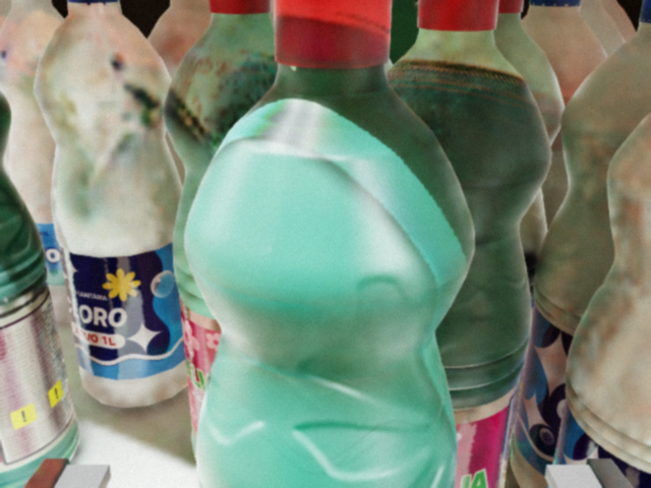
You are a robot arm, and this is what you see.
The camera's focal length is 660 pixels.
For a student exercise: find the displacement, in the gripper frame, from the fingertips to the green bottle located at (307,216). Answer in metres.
0.004 m left / 0.045 m up / 0.022 m forward

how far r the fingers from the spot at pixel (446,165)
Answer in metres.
0.073 m

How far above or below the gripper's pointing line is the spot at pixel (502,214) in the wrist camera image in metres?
0.021 m up

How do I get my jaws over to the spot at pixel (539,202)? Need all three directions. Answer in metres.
0.102 m right / 0.001 m up / 0.194 m forward

